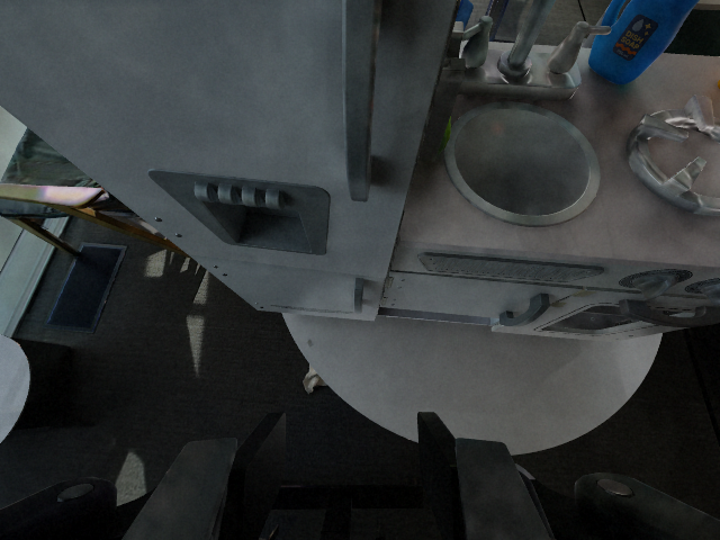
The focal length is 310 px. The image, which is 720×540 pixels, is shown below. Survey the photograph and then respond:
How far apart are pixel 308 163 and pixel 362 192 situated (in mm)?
45

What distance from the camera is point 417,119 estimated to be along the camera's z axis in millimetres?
157

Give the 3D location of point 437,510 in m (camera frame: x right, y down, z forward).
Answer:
(0.020, 0.063, 0.081)

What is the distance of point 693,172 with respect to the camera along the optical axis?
0.977 feet

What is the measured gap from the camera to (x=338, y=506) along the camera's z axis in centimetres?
97.9

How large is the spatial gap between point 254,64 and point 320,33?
0.117ft

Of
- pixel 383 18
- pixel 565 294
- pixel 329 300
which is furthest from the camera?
pixel 329 300

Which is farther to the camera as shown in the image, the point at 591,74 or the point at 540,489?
the point at 591,74

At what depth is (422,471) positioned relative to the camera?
9.9 centimetres

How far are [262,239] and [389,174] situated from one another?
187 mm

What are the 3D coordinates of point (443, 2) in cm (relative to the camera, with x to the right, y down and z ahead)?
(3.0, -9.5, 11.0)

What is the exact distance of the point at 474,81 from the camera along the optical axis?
354 mm

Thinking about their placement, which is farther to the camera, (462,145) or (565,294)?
(565,294)

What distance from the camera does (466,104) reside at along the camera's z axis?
0.363 meters

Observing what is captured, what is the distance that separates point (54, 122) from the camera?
192mm

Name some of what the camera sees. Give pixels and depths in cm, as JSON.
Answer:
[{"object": "sink basin", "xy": [507, 174], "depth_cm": 39.9}]

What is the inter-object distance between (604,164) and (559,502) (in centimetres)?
38.7

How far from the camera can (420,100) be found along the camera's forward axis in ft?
0.482
